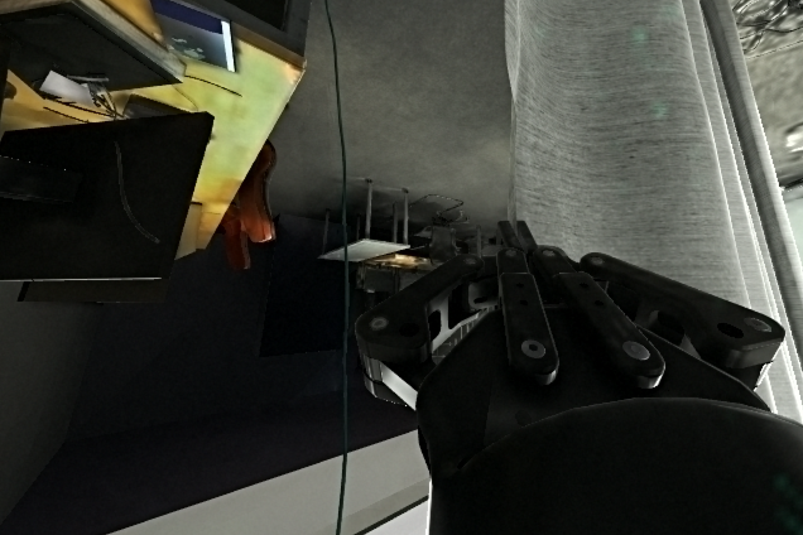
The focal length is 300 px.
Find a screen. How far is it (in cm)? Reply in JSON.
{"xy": [48, 179], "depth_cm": 60.2}
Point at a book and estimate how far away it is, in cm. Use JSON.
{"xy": [198, 41], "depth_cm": 71.3}
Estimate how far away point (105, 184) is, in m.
0.637
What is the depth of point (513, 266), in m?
0.116
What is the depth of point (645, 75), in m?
0.256
